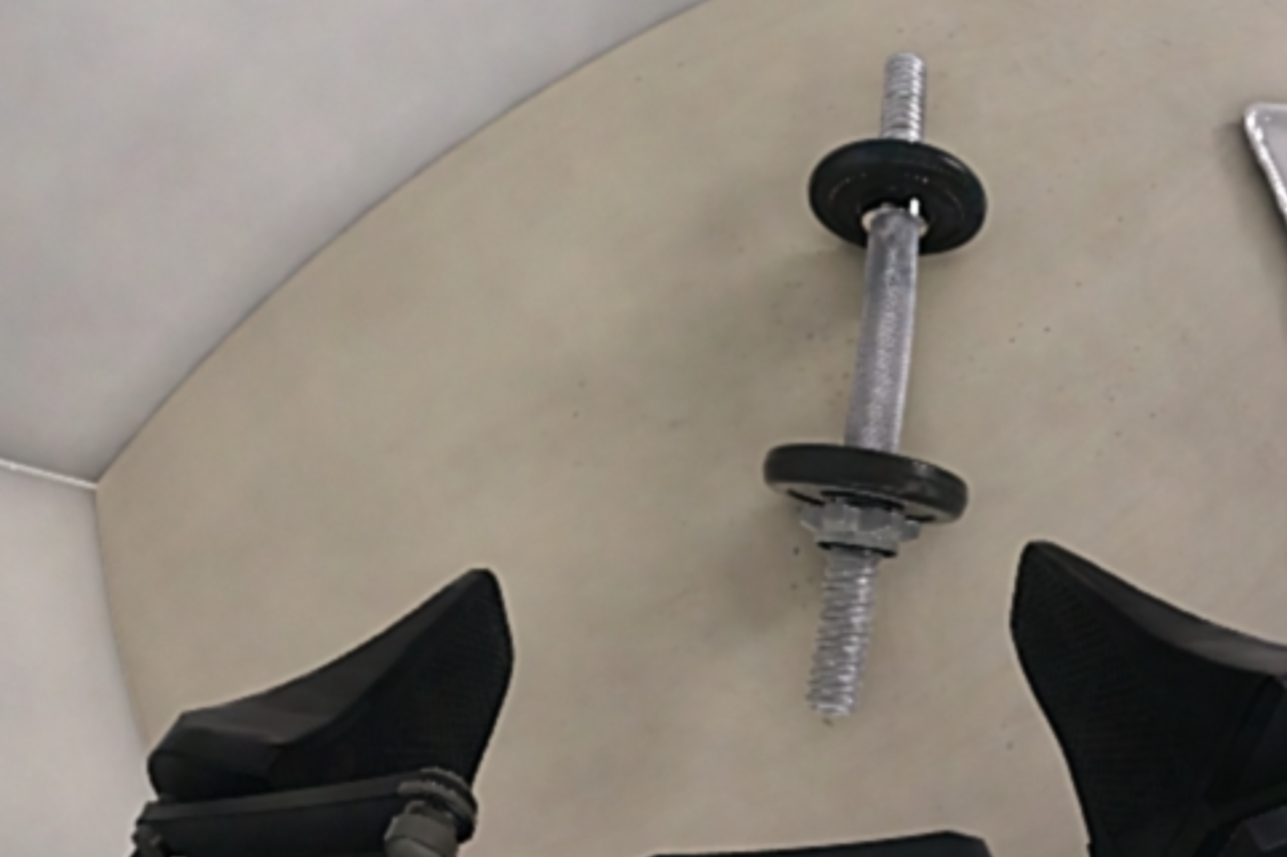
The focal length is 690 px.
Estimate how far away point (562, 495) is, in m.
0.38
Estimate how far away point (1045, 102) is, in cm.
37.2
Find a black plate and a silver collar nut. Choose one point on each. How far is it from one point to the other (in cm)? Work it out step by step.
Black plate: at (935, 489), depth ≈ 26.0 cm
Silver collar nut: at (861, 519), depth ≈ 28.1 cm
Gap in the image plane ≈ 2.9 cm
Depth gap = 28.1 − 26.0 = 2.1 cm
Straight-line distance = √(gap in the image plane² + depth gap²) = √(2.9² + 2.1²) = 3.6 cm
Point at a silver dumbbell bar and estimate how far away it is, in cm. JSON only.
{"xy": [877, 329], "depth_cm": 30.3}
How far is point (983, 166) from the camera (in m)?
0.37
